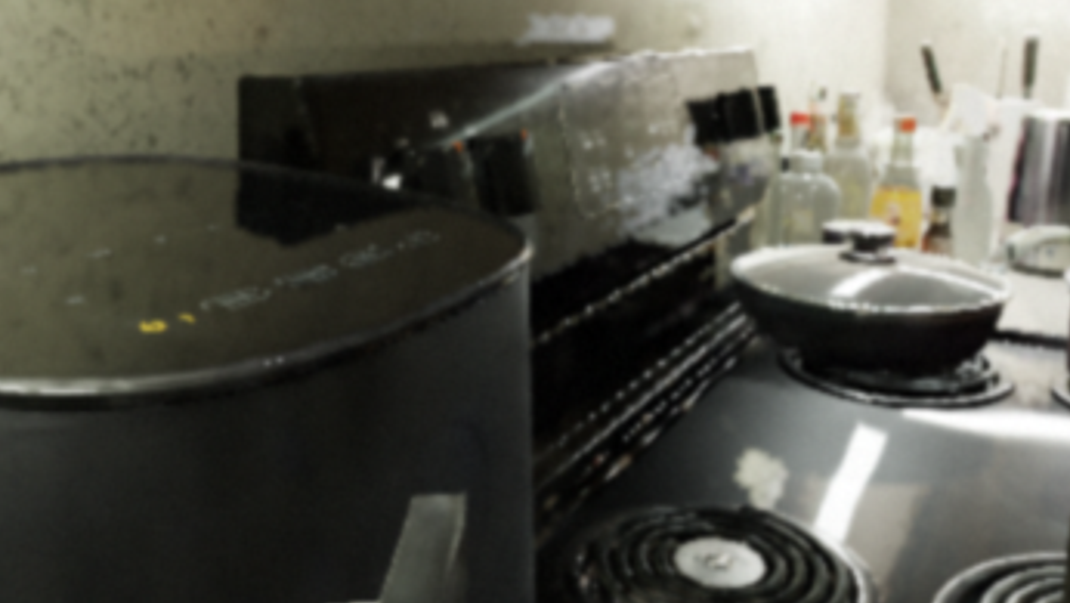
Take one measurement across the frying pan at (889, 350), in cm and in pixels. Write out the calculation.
Actual size: about 21.7 cm
Opposite edges: (749, 322), (989, 342)
Apparent size = sqrt((989 - 749)^2 + (342 - 322)^2) = 241 px
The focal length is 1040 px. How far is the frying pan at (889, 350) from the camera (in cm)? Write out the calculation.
Distance from the camera = focal length * actual size / apparent size = 1040 * 21.7 / 241 = 93.6 cm
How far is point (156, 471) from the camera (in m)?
0.250
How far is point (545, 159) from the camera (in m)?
0.717
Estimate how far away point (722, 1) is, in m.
1.383
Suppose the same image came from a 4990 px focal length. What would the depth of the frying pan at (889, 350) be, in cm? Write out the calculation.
Distance from the camera = focal length * actual size / apparent size = 4990 * 21.7 / 241 = 449.3 cm
